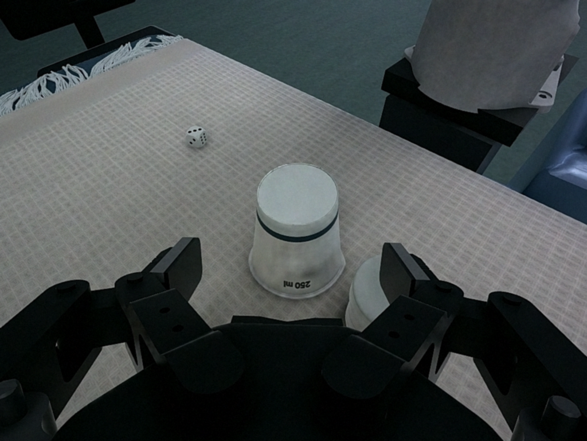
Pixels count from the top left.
(1) The white cup near 293,211 closer than the spot at 12,393? (yes/no)
Solution: No
(2) the depth at the spot at 324,333? Round it.
Solution: 8 cm
(3) Could you work out the distance between the spot at 527,119 and the white cup near 293,211? Round it.
Solution: 31 cm
(4) Tell me the distance from the viewpoint to the spot at 434,312. Round it.
Solution: 8 cm
(5) In terms of distance to the camera, which is greater: the spot at 550,425 or the spot at 527,119?
Solution: The spot at 527,119
(6) Estimate depth: the spot at 179,186. Round it.
Solution: 31 cm
(7) What's the depth of the spot at 259,170 in this frame? Round it.
Solution: 32 cm
